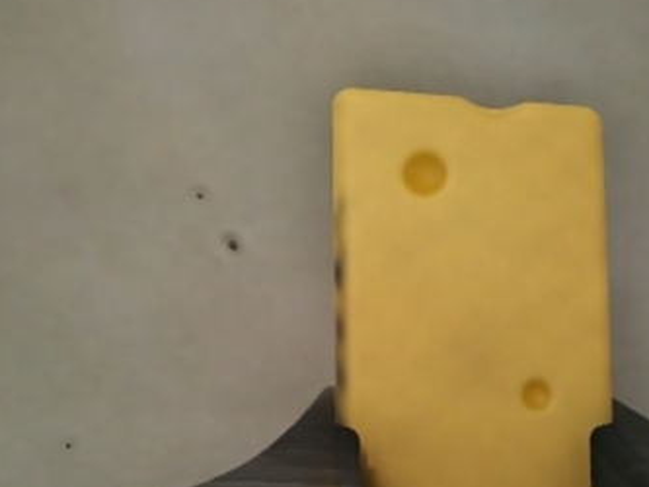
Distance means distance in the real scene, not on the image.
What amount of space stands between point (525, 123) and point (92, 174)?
0.072 m

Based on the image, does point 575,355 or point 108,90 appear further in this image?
point 108,90

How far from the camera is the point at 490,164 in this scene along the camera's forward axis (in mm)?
140

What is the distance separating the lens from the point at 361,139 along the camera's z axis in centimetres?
14.1

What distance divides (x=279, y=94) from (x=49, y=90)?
0.035 m

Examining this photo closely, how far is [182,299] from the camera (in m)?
0.192

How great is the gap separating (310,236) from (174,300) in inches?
1.05

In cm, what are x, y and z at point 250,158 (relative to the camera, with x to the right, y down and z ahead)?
(-1.2, -1.3, 17.6)

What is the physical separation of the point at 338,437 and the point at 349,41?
62mm

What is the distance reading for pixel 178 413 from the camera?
20.6 centimetres

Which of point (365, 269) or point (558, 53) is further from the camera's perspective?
point (558, 53)

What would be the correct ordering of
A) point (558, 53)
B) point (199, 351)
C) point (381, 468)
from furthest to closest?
point (199, 351)
point (558, 53)
point (381, 468)

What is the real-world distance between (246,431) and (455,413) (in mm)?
79

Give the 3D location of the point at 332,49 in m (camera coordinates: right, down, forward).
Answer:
(0.001, -0.029, 0.166)

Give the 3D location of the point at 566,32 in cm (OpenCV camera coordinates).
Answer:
(3.6, -3.1, 16.4)

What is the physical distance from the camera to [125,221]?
183 millimetres

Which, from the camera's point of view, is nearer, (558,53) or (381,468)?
(381,468)

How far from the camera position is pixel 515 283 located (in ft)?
0.453

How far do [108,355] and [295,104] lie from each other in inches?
2.34

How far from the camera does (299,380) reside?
202 mm

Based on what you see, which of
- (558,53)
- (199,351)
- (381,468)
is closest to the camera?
(381,468)

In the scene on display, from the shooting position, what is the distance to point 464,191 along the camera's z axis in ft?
0.460

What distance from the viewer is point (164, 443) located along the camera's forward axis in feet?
0.689
